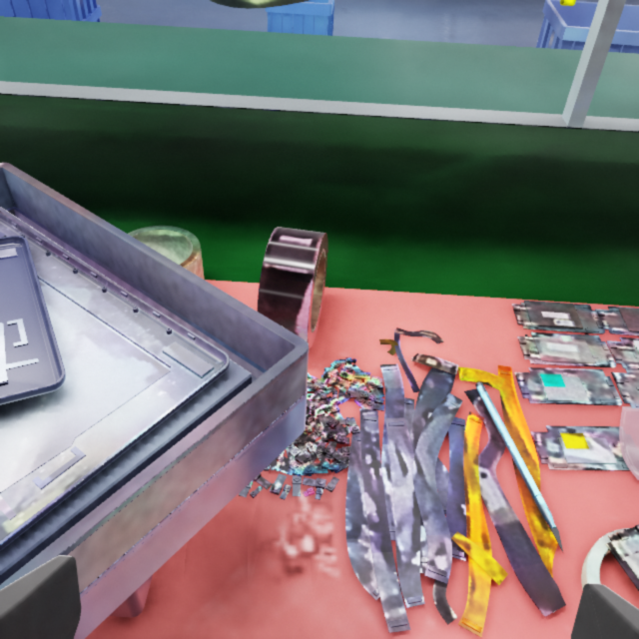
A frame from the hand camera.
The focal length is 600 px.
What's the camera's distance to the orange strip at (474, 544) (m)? 0.446m
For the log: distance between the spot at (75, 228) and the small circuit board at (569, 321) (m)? 0.501m
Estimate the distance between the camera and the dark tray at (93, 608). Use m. 0.269m
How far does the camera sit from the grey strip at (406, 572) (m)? 0.433m
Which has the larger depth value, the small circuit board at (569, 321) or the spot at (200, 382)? The small circuit board at (569, 321)
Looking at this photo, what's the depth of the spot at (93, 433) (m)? 0.297m
